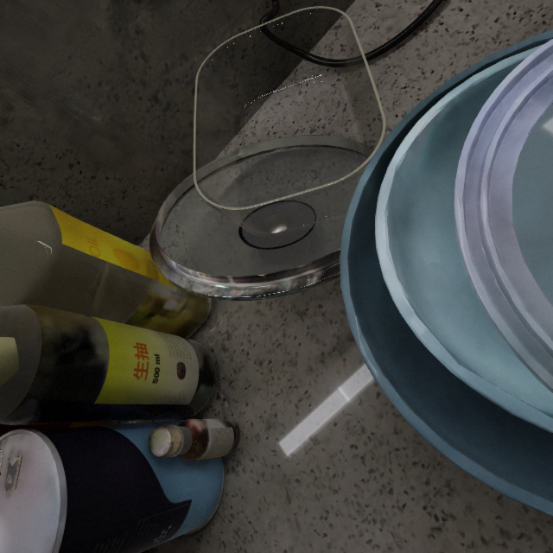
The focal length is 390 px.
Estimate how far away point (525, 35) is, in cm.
29.7
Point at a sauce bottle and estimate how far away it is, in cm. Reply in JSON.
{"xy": [71, 383], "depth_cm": 21.9}
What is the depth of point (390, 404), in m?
0.268
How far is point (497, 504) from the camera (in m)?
0.226
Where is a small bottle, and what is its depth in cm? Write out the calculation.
Pixel: (194, 431)
Edge pixels: (203, 419), (203, 458)
Size in pixels = 458 - 419 = 39 px
Real size ≈ 2.6 cm
Distance from the camera = focal length * real size / size in pixels = 390 * 2.6 / 39 = 26.0 cm
